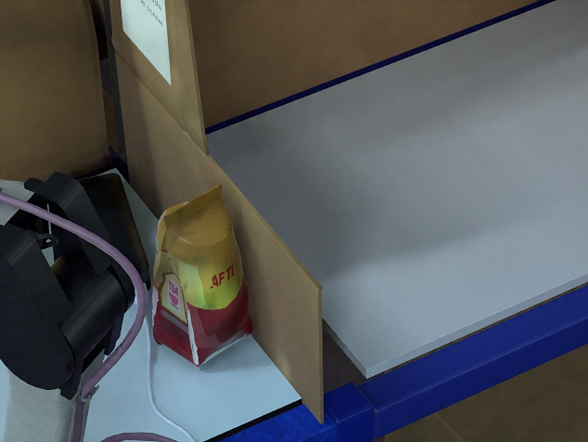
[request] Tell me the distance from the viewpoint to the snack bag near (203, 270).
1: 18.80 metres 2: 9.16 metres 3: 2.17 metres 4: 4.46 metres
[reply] 3
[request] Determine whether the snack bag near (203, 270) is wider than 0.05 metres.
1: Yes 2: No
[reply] 1
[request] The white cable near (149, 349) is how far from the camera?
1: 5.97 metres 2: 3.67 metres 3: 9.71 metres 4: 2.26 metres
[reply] 4
